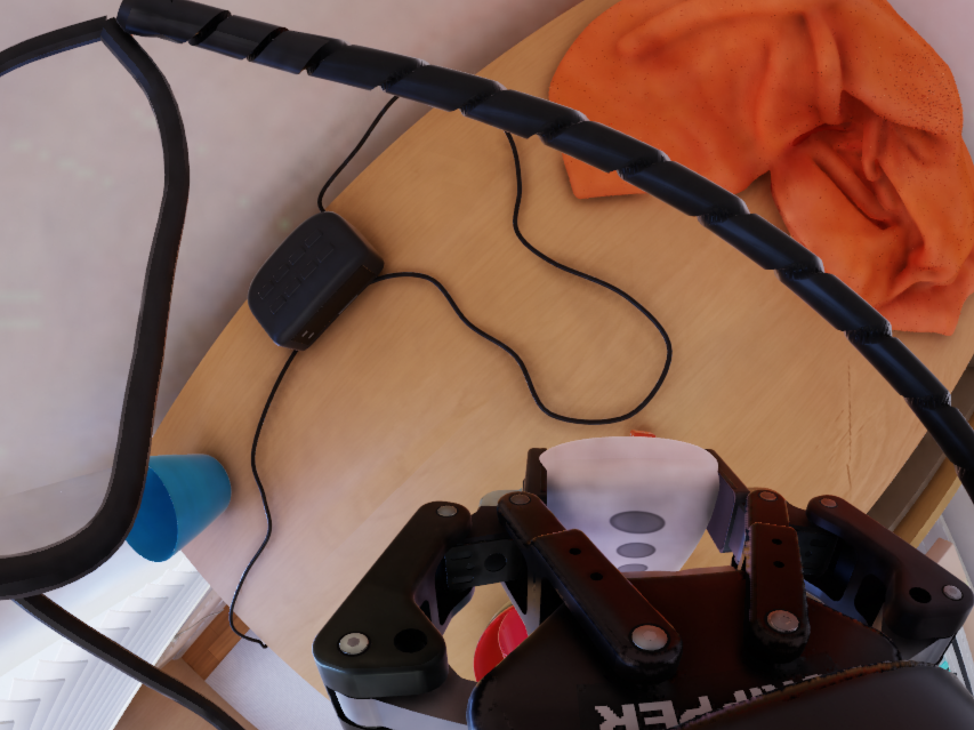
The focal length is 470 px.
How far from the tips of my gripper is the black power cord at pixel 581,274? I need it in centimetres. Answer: About 17.2 cm.
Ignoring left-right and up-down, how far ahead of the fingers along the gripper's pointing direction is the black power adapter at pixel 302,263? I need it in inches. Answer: 5.4 in along the approach axis.
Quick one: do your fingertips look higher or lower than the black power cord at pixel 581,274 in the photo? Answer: The fingertips are lower in the photo.
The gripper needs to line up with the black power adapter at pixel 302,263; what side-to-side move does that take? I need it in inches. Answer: About 7.3 in left.
